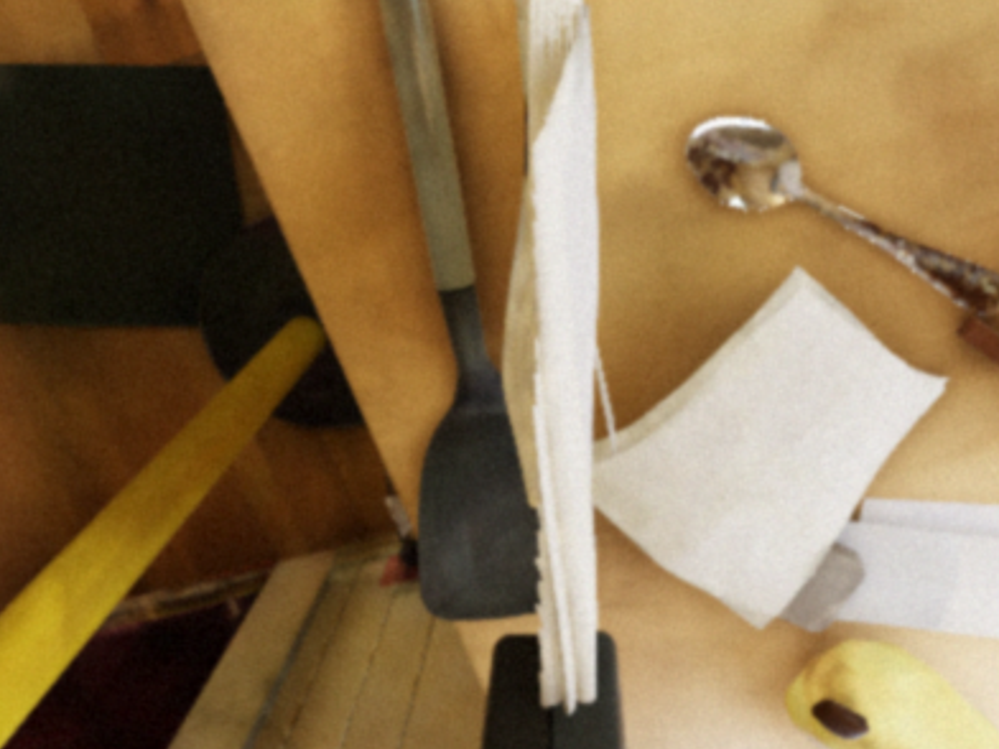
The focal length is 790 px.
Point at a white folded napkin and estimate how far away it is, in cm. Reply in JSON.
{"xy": [556, 449], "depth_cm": 6.5}
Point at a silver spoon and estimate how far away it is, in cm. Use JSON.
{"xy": [722, 159], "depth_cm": 37.7}
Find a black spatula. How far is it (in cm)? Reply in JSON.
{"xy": [459, 531], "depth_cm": 41.9}
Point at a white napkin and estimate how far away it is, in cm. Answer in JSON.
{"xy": [781, 487], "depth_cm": 38.8}
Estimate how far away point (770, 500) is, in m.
0.39
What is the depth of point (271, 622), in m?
1.22
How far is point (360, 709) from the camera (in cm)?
101.6
